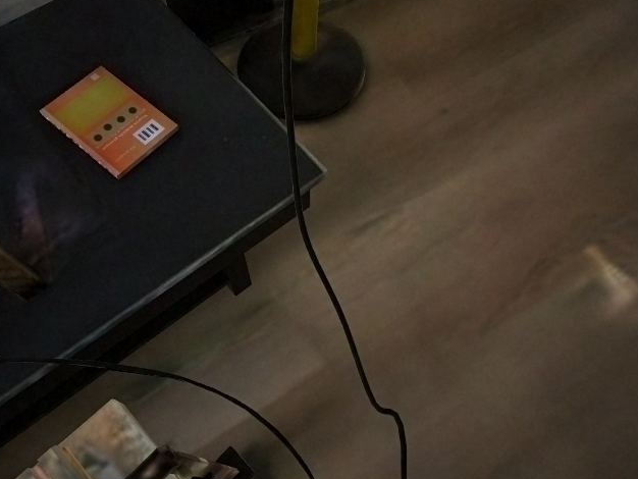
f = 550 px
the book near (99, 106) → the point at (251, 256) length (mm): 479
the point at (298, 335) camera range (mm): 1186
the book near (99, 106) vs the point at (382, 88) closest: book near (99, 106)
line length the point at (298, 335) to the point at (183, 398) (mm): 265
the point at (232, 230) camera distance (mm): 840
